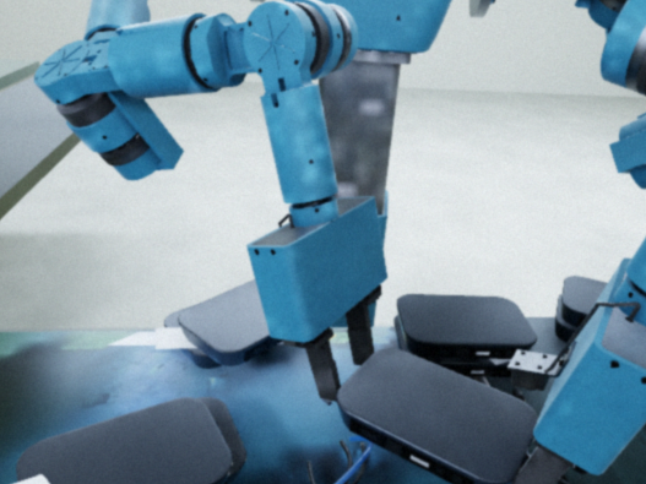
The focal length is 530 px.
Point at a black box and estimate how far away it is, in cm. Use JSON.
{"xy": [478, 417], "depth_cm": 46.0}
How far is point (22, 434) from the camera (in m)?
0.543
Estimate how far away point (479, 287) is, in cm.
239.6
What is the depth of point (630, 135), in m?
0.545
